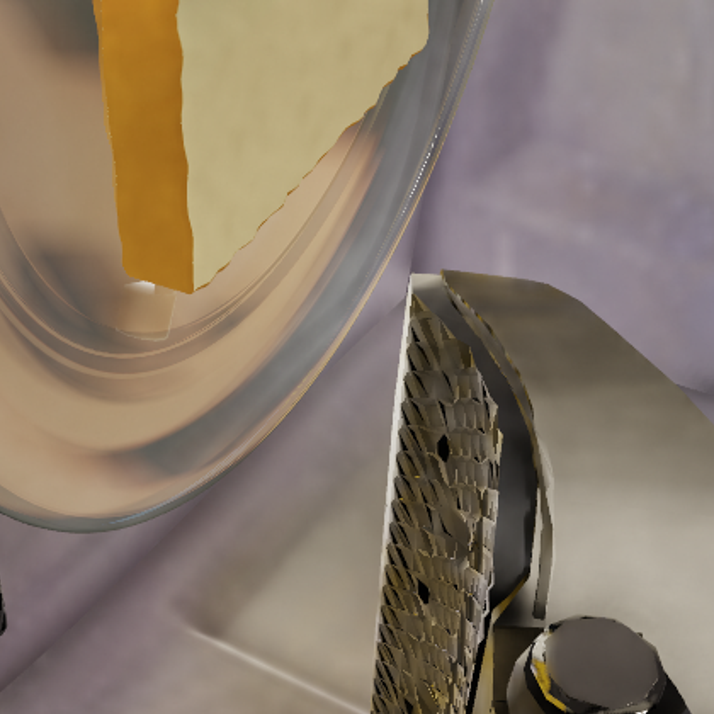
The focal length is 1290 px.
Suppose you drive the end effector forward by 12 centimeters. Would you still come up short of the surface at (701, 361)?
Yes.
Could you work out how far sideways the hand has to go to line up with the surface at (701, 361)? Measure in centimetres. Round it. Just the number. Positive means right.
15
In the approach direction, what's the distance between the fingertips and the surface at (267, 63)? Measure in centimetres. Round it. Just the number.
9
